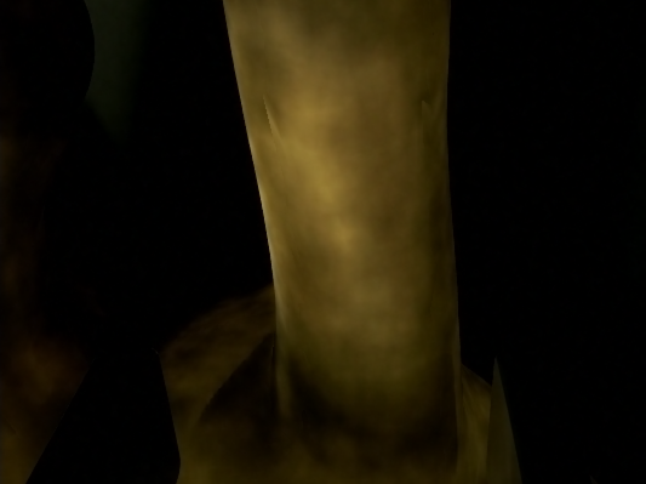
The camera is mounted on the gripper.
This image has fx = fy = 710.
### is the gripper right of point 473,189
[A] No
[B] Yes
A

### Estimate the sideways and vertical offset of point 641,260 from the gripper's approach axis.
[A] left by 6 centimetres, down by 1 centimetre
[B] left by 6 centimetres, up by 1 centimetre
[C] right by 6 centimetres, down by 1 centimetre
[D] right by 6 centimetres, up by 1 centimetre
C

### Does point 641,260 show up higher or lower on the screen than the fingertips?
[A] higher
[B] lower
A

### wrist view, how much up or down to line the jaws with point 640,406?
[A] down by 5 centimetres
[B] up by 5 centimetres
A

